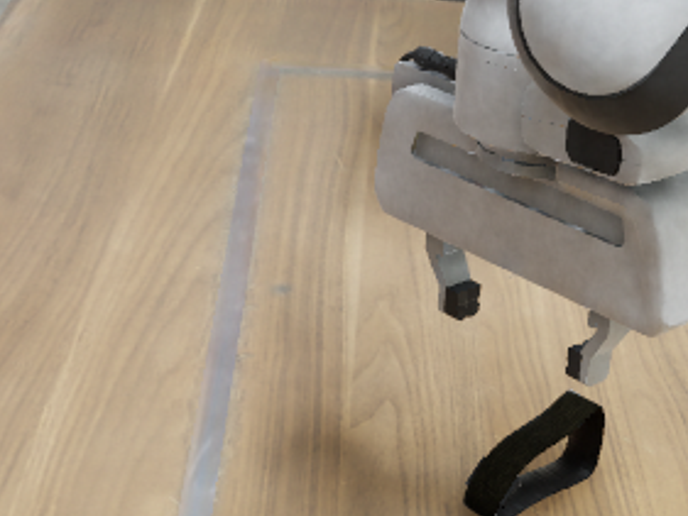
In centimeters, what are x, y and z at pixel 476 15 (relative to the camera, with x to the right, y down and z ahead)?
(6.1, -11.2, 79.8)

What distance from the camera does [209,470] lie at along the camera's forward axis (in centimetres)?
96.2

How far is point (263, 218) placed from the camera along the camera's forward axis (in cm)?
126.2

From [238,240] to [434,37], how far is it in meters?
0.478

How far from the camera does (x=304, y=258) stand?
120.6cm

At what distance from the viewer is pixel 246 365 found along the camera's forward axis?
1069 mm

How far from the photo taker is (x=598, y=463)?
978 mm

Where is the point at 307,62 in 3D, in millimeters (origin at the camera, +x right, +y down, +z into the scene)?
(-32, -175, 1560)

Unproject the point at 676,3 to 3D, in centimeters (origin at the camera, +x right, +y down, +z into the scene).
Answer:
(12.4, -9.5, 63.6)

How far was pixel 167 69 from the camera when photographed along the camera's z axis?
5.021ft

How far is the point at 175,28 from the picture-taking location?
1629mm

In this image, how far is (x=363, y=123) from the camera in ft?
4.704

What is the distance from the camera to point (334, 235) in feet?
4.066

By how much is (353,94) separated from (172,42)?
0.200 metres
